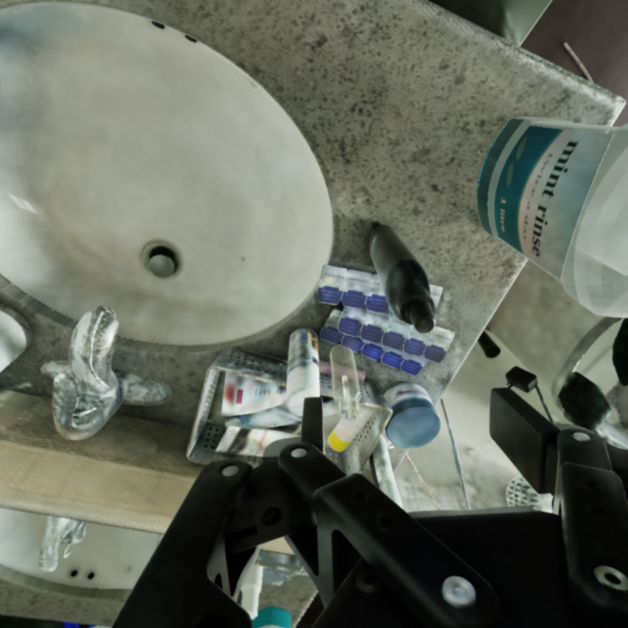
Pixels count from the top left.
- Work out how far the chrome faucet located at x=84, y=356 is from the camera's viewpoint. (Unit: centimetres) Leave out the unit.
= 41.1
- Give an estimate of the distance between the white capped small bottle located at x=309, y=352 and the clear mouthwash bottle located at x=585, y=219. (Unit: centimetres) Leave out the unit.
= 28.5
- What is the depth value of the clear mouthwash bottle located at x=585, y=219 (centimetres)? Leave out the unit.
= 24.8
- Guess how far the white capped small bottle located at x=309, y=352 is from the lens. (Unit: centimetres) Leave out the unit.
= 44.3
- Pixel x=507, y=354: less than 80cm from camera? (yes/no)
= no
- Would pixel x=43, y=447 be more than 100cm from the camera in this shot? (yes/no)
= no
